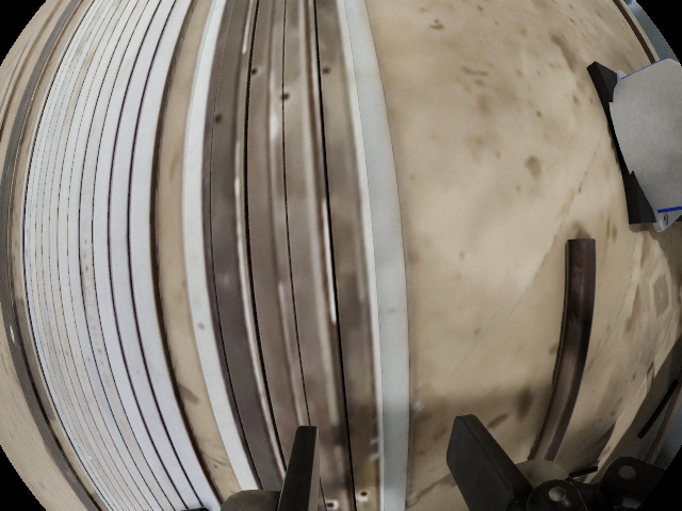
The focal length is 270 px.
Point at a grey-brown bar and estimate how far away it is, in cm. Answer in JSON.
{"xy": [350, 181], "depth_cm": 14.4}
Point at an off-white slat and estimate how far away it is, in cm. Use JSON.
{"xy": [54, 259], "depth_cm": 14.8}
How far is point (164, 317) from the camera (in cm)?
15.5
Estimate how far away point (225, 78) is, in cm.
14.3
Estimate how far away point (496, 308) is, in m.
0.154
